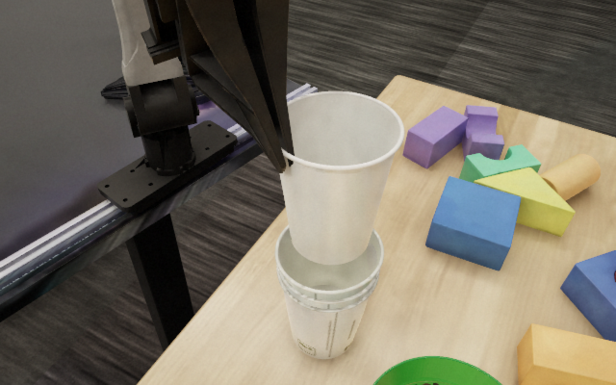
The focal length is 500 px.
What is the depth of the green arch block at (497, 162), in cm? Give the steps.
True size ≈ 8.1 cm
Endpoints: (462, 168), (535, 157)
Size in the image = √((535 − 462)² + (168 − 157)²) = 74 px
Depth = focal length × true size / size in the image = 500 × 8.1 / 74 = 54.7 cm
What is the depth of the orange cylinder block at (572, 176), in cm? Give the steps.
True size ≈ 3.6 cm
Endpoints: (564, 161), (581, 190)
Size in the image = √((581 − 564)² + (190 − 161)²) = 34 px
Depth = focal length × true size / size in the image = 500 × 3.6 / 34 = 52.9 cm
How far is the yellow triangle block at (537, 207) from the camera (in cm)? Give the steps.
True size ≈ 8.6 cm
Endpoints: (501, 174), (563, 232)
Size in the image = √((563 − 501)² + (232 − 174)²) = 85 px
Depth = focal length × true size / size in the image = 500 × 8.6 / 85 = 50.6 cm
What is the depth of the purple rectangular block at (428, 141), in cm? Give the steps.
True size ≈ 8.7 cm
Endpoints: (407, 158), (462, 114)
Size in the image = √((462 − 407)² + (158 − 114)²) = 70 px
Depth = focal length × true size / size in the image = 500 × 8.7 / 70 = 62.1 cm
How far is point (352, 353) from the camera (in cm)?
43.0
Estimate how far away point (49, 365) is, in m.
1.458
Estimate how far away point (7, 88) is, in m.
0.906
